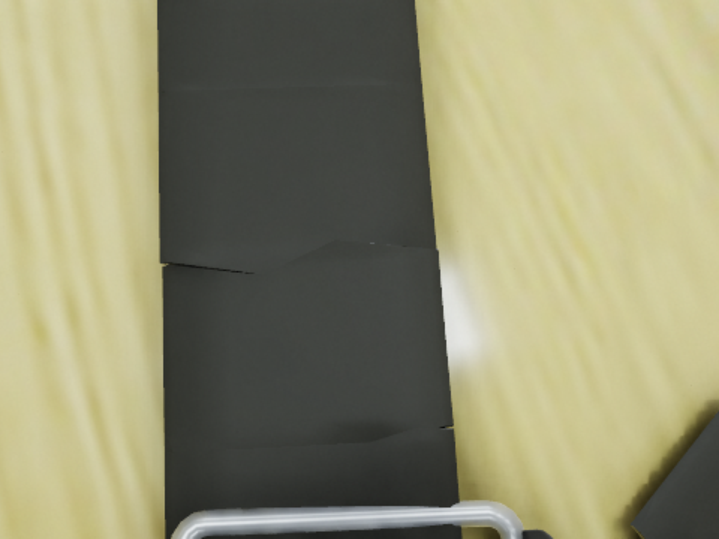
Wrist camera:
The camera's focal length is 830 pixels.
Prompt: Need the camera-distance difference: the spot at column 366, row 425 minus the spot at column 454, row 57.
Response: -2.3 cm

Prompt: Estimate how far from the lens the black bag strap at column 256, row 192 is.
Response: 11.4 cm

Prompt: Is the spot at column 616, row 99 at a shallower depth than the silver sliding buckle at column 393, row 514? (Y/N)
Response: N

